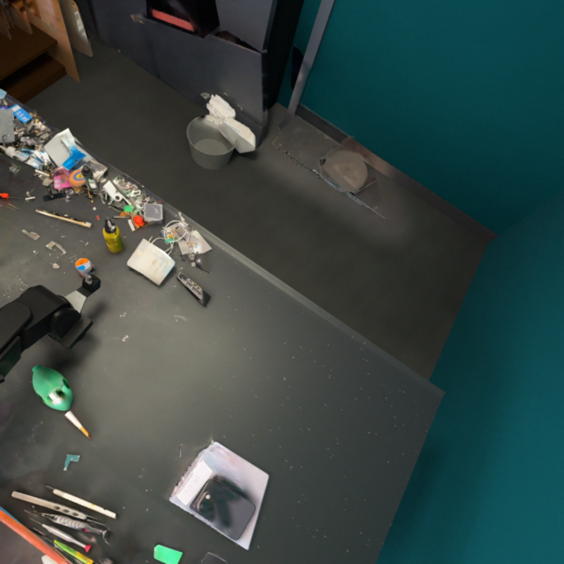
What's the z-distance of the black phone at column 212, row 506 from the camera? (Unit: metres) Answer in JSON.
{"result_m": 0.805}

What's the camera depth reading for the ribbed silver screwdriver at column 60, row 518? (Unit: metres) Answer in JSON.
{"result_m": 0.748}

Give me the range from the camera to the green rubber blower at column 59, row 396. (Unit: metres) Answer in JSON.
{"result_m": 0.798}

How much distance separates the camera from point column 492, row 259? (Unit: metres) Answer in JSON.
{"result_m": 2.066}

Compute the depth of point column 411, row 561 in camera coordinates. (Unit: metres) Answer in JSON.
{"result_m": 1.224}

